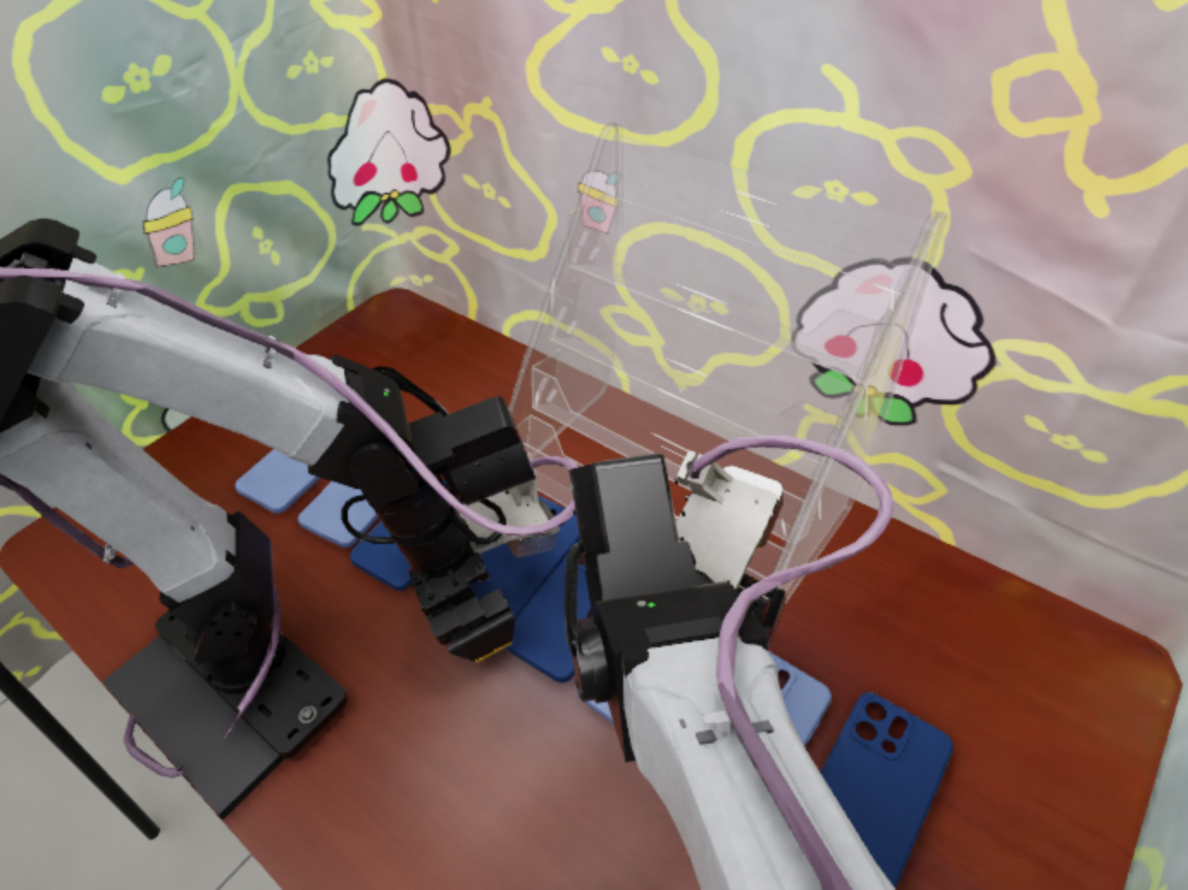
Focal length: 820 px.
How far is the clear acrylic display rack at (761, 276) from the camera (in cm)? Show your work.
True size ≈ 32.9 cm
Edge pixels: (549, 284), (898, 378)
Size in pixels = √((898 - 549)² + (378 - 284)²) = 361 px
Distance from the camera = focal length × true size / size in pixels = 820 × 32.9 / 361 = 74.7 cm
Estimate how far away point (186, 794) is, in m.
1.39
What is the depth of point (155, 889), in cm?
128.4
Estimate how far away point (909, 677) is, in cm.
68.1
